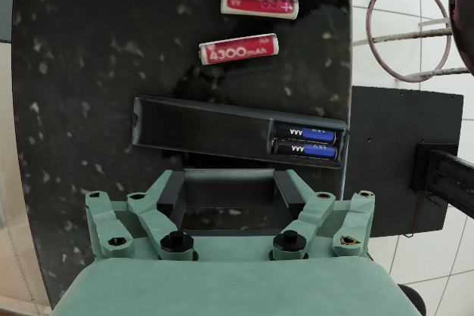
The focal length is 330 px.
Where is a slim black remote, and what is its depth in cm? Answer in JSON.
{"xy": [183, 122], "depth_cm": 21.7}
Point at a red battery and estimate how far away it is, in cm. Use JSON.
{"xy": [283, 6], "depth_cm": 19.9}
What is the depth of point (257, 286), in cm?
7.1
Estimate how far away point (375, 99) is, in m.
0.974
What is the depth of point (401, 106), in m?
0.979
